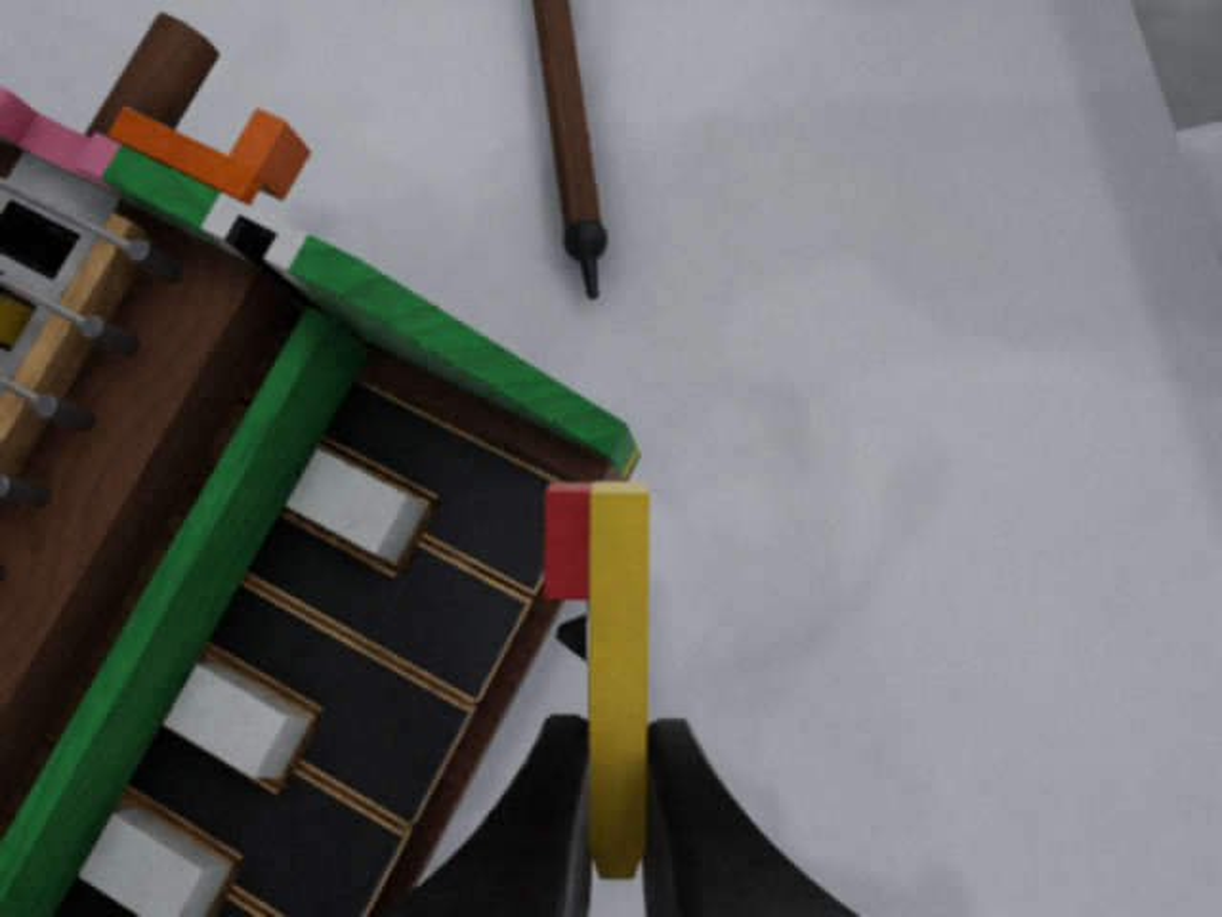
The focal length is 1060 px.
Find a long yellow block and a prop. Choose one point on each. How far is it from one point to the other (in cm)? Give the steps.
Long yellow block: at (581, 535), depth ≈ 14.4 cm
Prop: at (564, 69), depth ≈ 31.5 cm
Difference in the image plane ≈ 12.7 cm
Depth difference = 31.5 - 14.4 = 17.1 cm
Distance = √(difference in the image plane² + depth difference²) = √(12.7² + 17.1²) = 21.3 cm
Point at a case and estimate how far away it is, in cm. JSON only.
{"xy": [174, 298], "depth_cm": 21.3}
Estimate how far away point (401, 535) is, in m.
0.226
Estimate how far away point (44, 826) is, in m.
0.201
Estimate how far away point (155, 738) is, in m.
0.227
